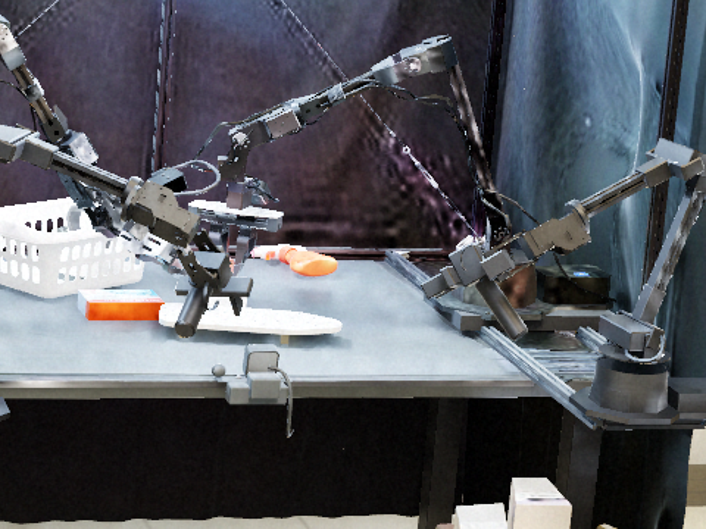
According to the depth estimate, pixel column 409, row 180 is 410 centimetres from the camera.
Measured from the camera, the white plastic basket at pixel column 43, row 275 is 361 centimetres away.
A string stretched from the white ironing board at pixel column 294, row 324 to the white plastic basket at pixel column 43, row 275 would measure 43 centimetres.
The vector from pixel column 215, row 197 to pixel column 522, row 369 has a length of 80 centimetres.
